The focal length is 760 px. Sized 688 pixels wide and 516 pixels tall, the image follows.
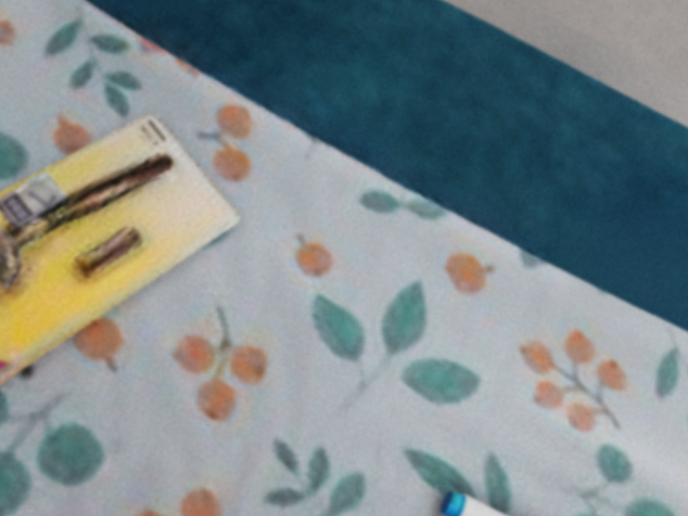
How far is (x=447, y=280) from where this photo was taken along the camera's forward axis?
1.564ft

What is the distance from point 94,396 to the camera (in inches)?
15.50

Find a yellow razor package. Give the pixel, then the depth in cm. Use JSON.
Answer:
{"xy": [145, 224], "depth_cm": 43.6}

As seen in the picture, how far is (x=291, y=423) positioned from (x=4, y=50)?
0.295m

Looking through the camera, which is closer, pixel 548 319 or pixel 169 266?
pixel 169 266

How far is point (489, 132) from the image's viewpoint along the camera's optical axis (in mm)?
537

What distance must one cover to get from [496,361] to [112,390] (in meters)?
0.225

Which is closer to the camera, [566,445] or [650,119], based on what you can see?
[566,445]

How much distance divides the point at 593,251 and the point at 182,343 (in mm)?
279

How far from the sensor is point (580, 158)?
54.7 centimetres

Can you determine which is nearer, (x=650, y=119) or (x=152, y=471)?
(x=152, y=471)

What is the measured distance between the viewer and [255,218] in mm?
461

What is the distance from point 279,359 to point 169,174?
0.429 ft

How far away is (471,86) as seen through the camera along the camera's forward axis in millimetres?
550

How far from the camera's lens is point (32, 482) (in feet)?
1.211

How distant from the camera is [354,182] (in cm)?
49.0

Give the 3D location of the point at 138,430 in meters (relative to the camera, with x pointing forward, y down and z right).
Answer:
(0.392, 0.091, -0.108)

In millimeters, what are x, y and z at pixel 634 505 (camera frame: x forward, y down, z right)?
(445, 142, 165)
